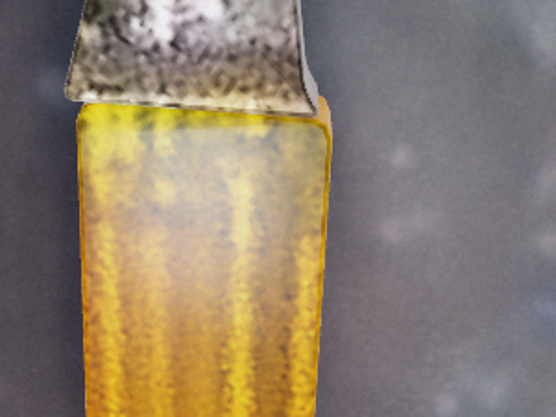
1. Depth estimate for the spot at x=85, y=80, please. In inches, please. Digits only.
3.8
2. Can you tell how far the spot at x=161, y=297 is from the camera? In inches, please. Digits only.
4.0
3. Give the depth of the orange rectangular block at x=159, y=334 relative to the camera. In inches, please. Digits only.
4.1
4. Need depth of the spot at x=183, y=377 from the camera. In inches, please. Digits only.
4.2
